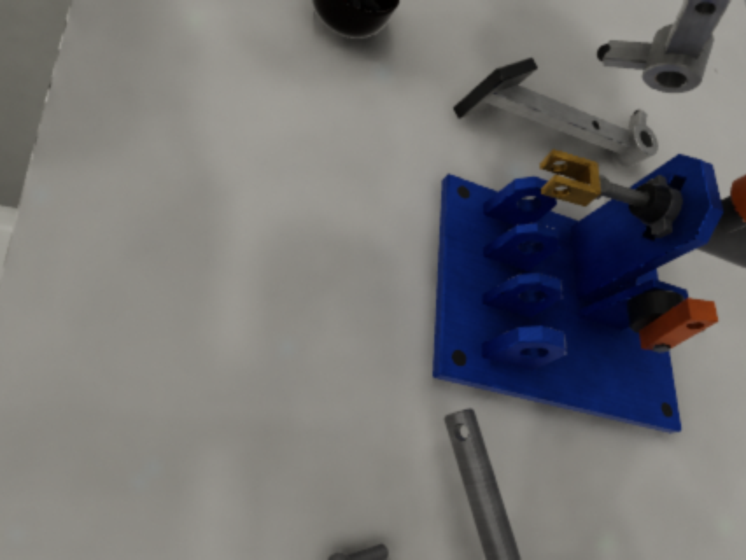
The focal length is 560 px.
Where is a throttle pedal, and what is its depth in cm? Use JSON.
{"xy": [685, 37], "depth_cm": 22.4}
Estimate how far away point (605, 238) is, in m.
0.300
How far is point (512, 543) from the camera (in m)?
0.194
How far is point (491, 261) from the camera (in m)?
0.295
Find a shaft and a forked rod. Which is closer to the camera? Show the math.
Shaft: at (478, 489), depth ≈ 19.9 cm
Forked rod: at (584, 168), depth ≈ 25.7 cm
Comparison: 19.9 < 25.7
Closer to the camera: shaft
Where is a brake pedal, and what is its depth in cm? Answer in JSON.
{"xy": [575, 123], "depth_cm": 35.3}
